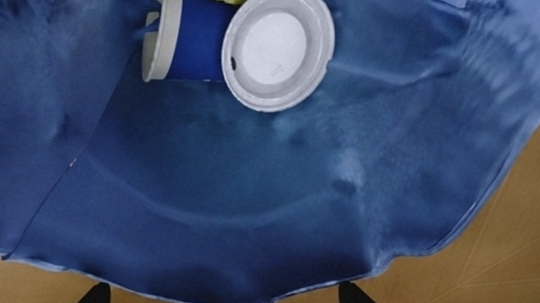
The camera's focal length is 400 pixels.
<question>How far are the gripper fingertips from the white cup lid?
[A] 21.9 cm
[B] 10.9 cm</question>
<answer>[A] 21.9 cm</answer>
<question>How far do the fingertips need to slide left or right to match up with pixel (413, 65)?
[A] 10.6 cm to the left
[B] 10.6 cm to the right</question>
<answer>[B] 10.6 cm to the right</answer>
<question>how far is pixel (37, 248) in front of gripper along the direction its pointing
[A] 10.4 cm
[B] 4.9 cm
[C] 3.3 cm
[D] 7.1 cm</question>
<answer>[B] 4.9 cm</answer>
<question>Tell me which way, left or right, the TCP should go for pixel (37, 248).
[A] left
[B] right</question>
<answer>[A] left</answer>
<question>how far ahead along the gripper direction is pixel (413, 65)
[A] 2.7 cm
[B] 12.6 cm
[C] 7.5 cm
[D] 4.5 cm</question>
<answer>[B] 12.6 cm</answer>
